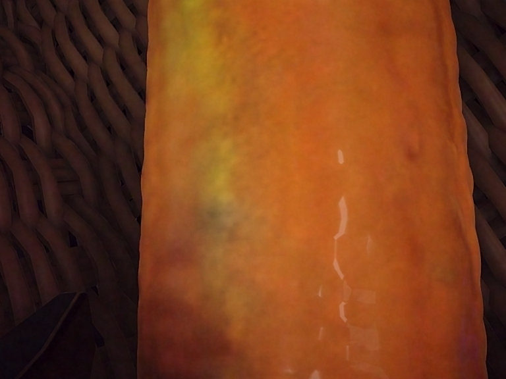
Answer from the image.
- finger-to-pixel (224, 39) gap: 39 millimetres
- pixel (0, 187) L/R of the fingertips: left
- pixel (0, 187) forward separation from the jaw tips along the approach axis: 36 millimetres
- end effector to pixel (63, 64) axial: 78 millimetres
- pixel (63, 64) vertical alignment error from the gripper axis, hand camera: up: 10 millimetres
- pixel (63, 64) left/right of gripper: left
